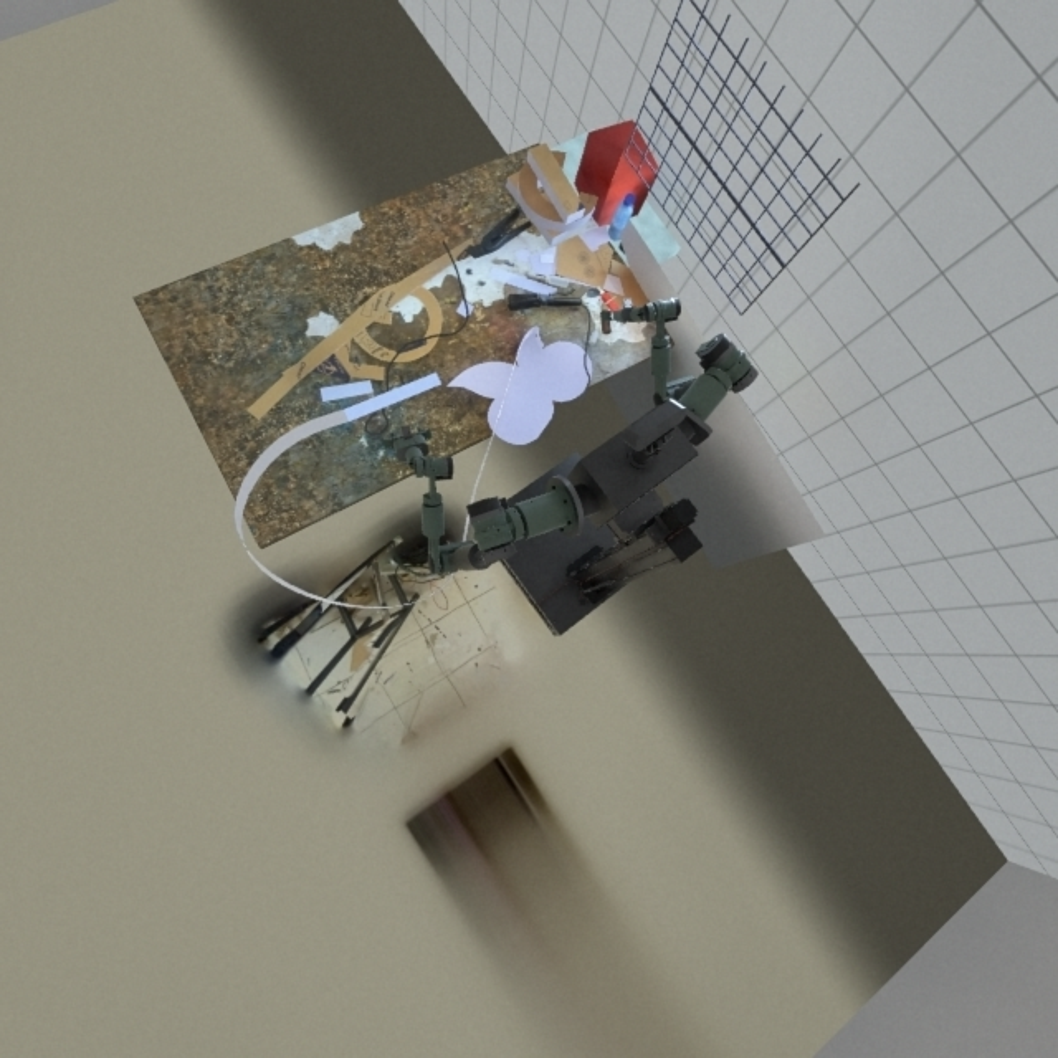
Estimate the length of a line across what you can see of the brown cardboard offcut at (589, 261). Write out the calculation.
True span ≈ 22.0 cm
Endpoints: (555, 252), (609, 267)
Span in the image = √((609 - 555)² + (267 - 252)²) = 56 px
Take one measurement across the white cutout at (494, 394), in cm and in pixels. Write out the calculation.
True span ≈ 35.4 cm
Endpoints: (468, 368), (537, 437)
Span in the image = √((537 - 468)² + (437 - 368)²) = 98 px
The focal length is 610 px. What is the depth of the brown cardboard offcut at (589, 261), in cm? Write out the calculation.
Depth = focal length × true span / span in the image = 610 × 22.0 / 56 = 239.6 cm
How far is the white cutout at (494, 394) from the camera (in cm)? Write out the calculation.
Depth = focal length × true span / span in the image = 610 × 35.4 / 98 = 220.3 cm
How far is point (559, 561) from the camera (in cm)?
251.3
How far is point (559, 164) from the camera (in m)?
2.354
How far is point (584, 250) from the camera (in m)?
2.403
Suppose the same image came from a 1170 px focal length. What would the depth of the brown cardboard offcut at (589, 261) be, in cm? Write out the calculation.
Depth = focal length × true span / span in the image = 1170 × 22.0 / 56 = 459.6 cm
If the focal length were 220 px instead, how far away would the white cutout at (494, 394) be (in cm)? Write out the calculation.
Depth = focal length × true span / span in the image = 220 × 35.4 / 98 = 79.5 cm
